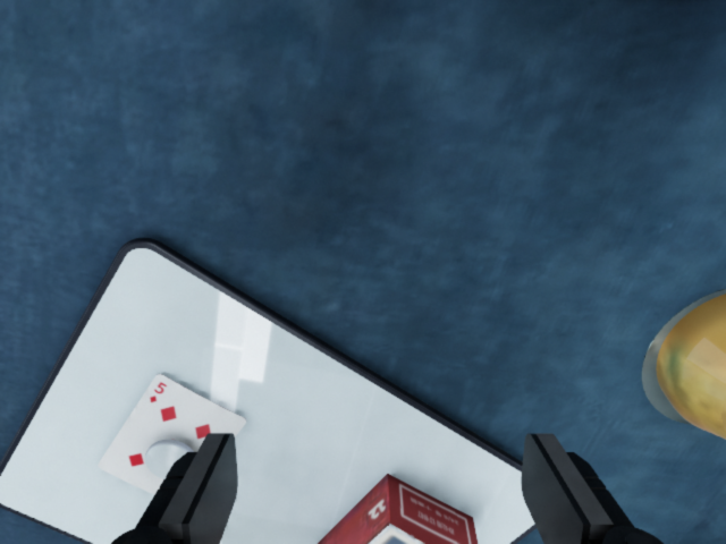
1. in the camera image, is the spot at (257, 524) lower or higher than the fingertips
lower
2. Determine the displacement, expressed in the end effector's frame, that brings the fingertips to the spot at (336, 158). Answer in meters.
left: 0.02 m, up: 0.08 m and forward: 0.10 m
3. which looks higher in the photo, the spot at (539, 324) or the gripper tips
the spot at (539, 324)
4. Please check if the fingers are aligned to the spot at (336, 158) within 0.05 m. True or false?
false
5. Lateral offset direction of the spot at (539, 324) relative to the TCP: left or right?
right
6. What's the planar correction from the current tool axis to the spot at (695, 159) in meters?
right: 0.15 m and up: 0.08 m
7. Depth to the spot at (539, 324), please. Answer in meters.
0.26 m
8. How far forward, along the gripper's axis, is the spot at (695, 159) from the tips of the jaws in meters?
0.10 m
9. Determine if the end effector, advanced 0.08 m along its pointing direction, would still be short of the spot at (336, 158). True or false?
true
